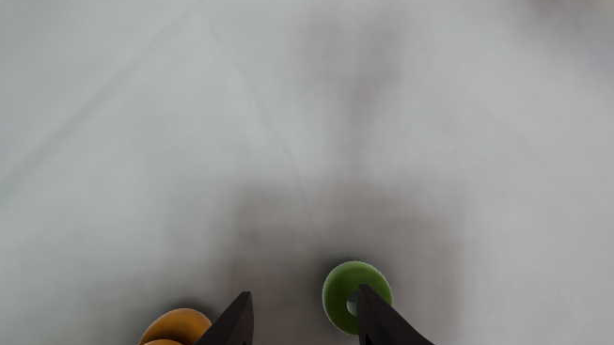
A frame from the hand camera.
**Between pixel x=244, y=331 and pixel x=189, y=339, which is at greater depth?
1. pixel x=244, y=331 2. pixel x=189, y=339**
2. pixel x=189, y=339

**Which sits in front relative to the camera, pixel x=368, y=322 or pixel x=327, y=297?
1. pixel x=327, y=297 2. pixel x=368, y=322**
2. pixel x=368, y=322

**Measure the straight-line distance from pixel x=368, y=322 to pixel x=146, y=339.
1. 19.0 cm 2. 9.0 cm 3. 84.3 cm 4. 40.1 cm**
2. 9.0 cm

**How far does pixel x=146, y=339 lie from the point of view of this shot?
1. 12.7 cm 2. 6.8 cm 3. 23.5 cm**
1. 12.7 cm

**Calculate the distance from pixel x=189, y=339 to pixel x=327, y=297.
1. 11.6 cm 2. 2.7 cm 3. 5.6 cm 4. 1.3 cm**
3. 5.6 cm

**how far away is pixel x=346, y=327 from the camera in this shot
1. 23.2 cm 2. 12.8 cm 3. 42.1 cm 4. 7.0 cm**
2. 12.8 cm

